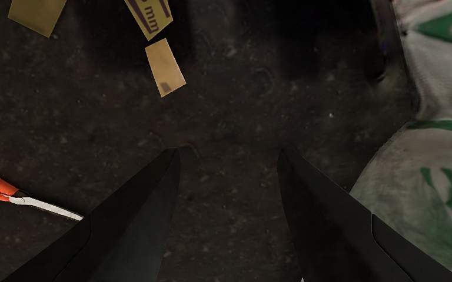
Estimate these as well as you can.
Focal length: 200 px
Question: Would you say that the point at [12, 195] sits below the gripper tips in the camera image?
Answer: Yes

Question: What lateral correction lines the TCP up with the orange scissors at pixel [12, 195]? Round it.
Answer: 15 cm left

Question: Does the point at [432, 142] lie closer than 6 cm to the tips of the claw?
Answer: No

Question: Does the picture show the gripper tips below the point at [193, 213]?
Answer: No

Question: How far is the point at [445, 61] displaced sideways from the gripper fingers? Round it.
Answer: 8 cm right

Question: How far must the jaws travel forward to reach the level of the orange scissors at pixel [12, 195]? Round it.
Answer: Roughly 3 cm

